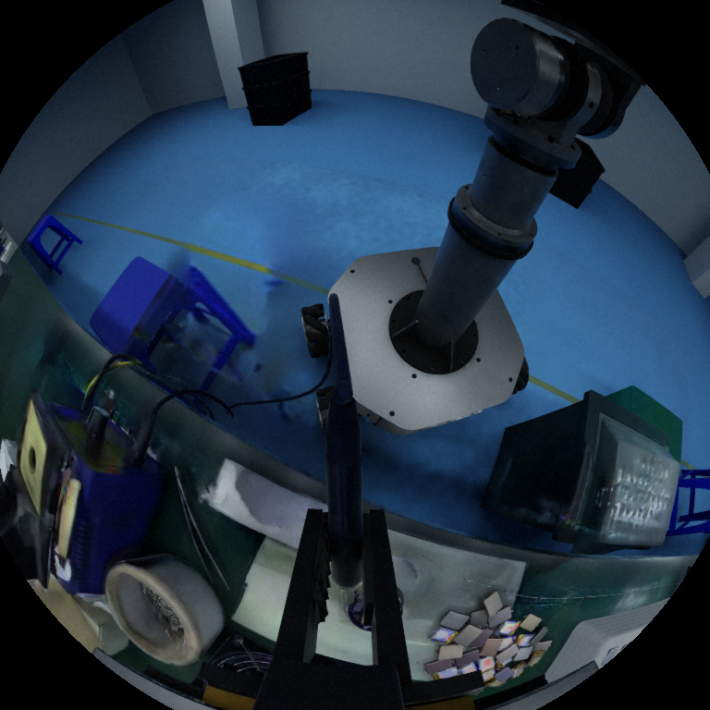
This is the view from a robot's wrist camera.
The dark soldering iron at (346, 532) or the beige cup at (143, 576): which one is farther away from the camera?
beige cup
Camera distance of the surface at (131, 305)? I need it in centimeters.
59.4
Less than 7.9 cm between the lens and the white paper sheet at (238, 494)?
No.
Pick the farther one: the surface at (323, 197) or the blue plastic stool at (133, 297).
surface at (323, 197)
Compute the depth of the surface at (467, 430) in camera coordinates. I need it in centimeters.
92.1
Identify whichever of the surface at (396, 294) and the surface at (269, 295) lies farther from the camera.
surface at (269, 295)
